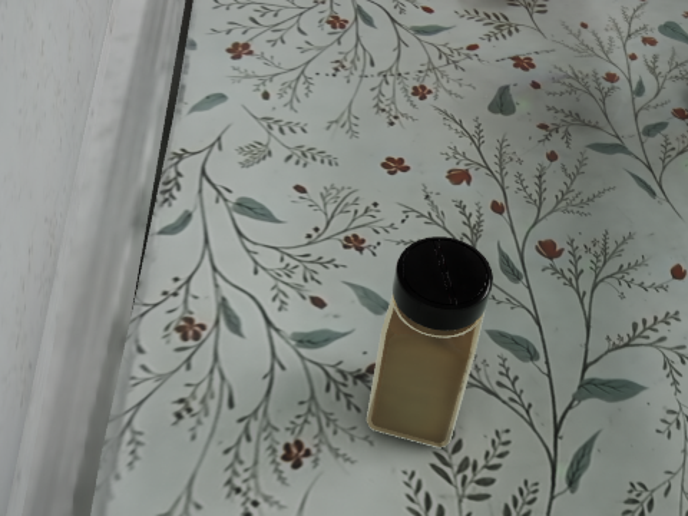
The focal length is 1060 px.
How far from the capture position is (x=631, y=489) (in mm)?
519

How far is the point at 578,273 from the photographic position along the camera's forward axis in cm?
61.0

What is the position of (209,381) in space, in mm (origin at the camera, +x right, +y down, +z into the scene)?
(-68, 63, 542)

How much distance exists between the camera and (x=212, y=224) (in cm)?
61.4

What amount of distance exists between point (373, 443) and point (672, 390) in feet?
0.535

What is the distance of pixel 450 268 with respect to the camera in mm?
462

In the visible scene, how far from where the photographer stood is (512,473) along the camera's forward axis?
520 mm

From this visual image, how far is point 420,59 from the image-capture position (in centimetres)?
72.8

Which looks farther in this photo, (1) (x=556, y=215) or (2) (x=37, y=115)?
(1) (x=556, y=215)

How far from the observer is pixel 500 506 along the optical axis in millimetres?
508

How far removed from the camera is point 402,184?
2.122 ft

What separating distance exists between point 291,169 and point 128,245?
4.32 inches

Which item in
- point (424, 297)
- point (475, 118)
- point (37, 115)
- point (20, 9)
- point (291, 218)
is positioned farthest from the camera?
point (475, 118)

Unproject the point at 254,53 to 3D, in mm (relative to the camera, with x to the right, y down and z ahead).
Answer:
(-61, -138, 719)

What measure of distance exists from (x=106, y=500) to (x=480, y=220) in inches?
10.72

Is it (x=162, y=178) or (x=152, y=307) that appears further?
(x=162, y=178)

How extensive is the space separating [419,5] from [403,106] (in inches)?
4.49
